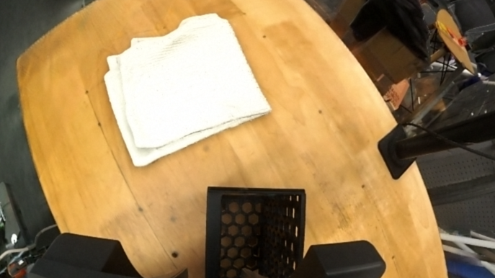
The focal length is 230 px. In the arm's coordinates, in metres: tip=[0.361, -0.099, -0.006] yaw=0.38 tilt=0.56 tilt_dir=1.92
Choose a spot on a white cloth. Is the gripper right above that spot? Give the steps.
White cloth: pixel (187, 92)
Where the gripper would land: (214, 268)
Gap right in the picture ≈ -0.044 m
Gap up in the picture ≈ 0.200 m
Picture right, in the arm's axes = (cos(yaw), sin(yaw)) = (cos(0.38), sin(0.38)) = (0.929, 0.371)
Picture up, in the arm's axes = (-sin(yaw), cos(yaw)) = (-0.371, 0.929)
Move = gap right × picture right + gap up × picture up = -0.044 × (0.929, 0.371) + 0.200 × (-0.371, 0.929) = (-0.115, 0.169) m
Target = tip + move = (0.361, -0.099) + (-0.115, 0.169) = (0.246, 0.070) m
Distance to move = √((-0.115)² + 0.169²) = 0.204 m
Lined up (within 0.02 m)? 0.204 ≥ 0.02, so no
